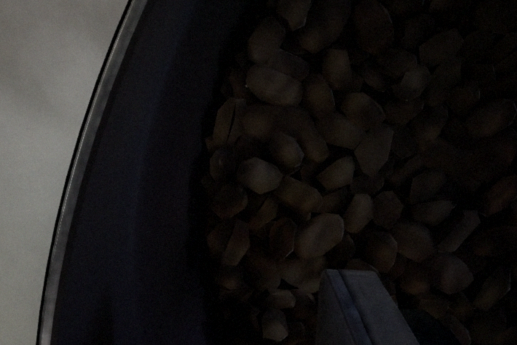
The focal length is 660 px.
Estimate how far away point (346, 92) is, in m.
0.15
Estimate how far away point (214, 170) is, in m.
0.16
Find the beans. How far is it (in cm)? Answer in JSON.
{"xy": [355, 157], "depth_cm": 15.7}
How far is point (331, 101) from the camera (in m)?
0.15
